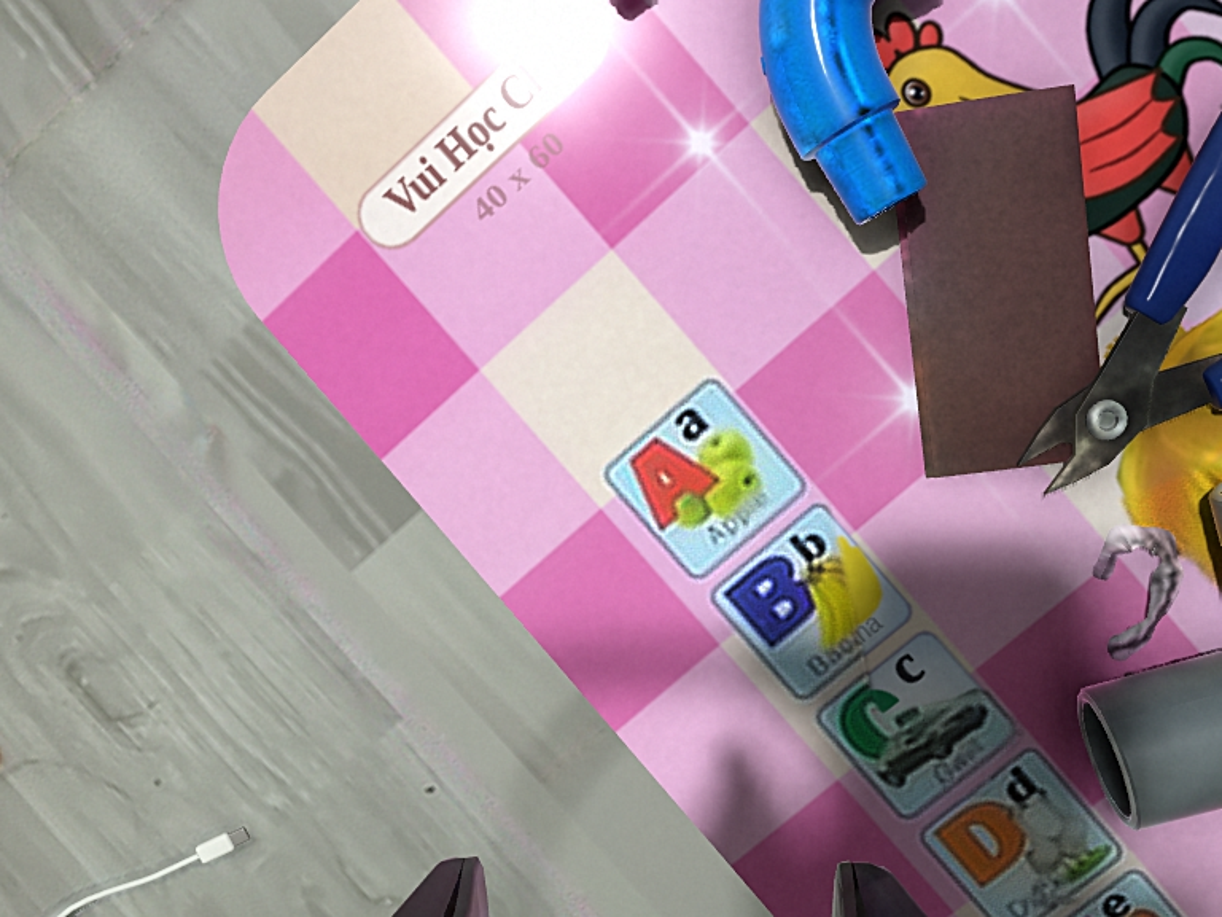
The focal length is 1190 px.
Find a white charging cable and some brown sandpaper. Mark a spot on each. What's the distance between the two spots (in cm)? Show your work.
White charging cable: at (215, 846), depth ≈ 56.7 cm
Brown sandpaper: at (1025, 320), depth ≈ 22.8 cm
Gap across the image ≈ 34.2 cm
Depth gap = 56.7 - 22.8 = 33.9 cm
Total distance = √(gap across the image² + depth gap²) = √(34.2² + 33.9²) = 48.2 cm
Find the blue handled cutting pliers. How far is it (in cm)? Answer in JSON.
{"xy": [1160, 280], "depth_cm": 21.9}
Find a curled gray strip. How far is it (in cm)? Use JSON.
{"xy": [1165, 586], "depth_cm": 23.2}
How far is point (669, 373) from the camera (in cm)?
23.7
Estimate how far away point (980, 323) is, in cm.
22.9
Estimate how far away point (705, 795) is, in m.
0.247
